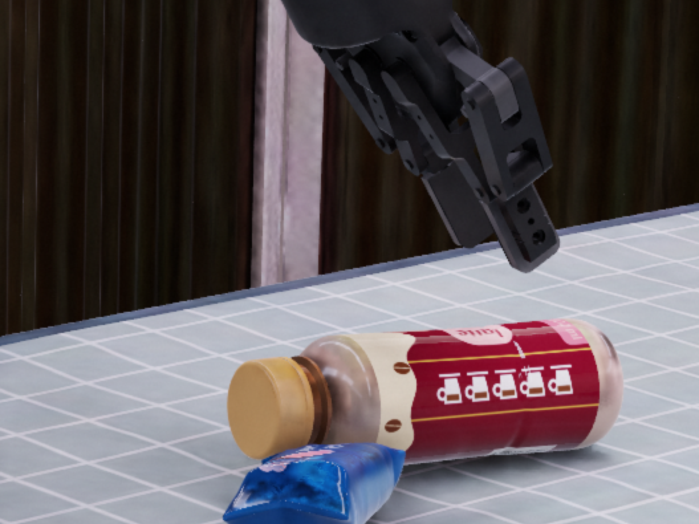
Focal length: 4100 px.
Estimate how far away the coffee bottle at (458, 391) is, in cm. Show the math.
Actual span ≈ 5.3 cm
Endpoints: (454, 329), (463, 457)
Span in pixels = √((463 - 454)² + (457 - 329)²) = 128 px
Distance = focal length · actual span / span in pixels = 4100 · 5.3 / 128 = 169.8 cm
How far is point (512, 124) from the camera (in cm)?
160.3
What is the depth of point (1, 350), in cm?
184.9
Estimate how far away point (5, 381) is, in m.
1.804
